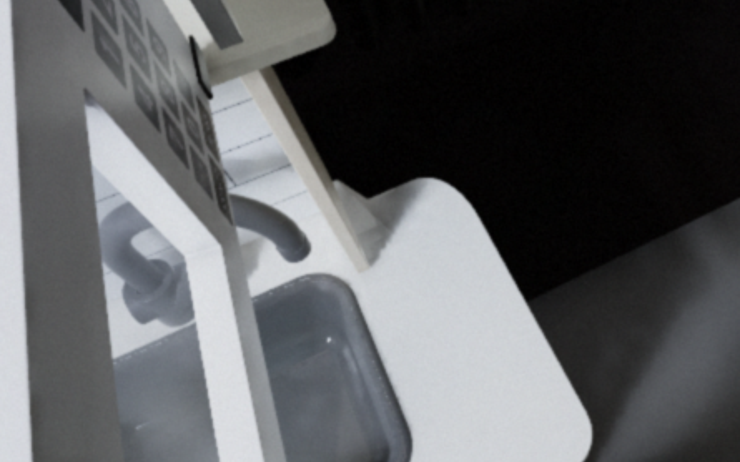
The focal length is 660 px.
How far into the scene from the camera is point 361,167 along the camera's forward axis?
1274 mm

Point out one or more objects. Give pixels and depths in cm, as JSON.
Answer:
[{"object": "tap spout", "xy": [270, 221], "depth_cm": 44.3}, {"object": "microwave door", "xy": [62, 165], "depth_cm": 13.6}]

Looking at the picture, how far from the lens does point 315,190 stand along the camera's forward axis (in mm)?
432

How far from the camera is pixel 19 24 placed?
5.50 inches

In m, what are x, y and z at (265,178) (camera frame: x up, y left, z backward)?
(0.039, 0.069, -0.516)

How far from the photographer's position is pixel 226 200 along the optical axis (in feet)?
0.834

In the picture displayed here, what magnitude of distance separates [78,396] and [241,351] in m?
0.095

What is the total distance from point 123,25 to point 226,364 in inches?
3.93

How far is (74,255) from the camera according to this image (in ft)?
0.421

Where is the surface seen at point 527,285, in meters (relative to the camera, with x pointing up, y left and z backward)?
(-0.091, -0.271, -1.073)

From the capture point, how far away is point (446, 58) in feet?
4.462

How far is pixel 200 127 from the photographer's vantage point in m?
0.254

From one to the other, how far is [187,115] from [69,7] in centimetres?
7.4

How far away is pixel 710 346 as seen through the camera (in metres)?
0.948
